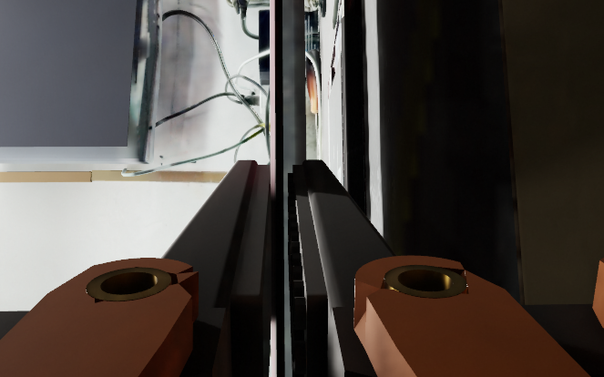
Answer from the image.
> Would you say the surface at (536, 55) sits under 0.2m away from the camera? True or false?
true
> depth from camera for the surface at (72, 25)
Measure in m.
approximately 0.865m
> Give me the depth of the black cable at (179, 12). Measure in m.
approximately 0.913m
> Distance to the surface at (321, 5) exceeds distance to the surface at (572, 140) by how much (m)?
approximately 0.620m
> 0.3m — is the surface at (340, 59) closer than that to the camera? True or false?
false
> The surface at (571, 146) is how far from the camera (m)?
approximately 0.123m
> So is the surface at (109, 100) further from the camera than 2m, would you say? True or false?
false
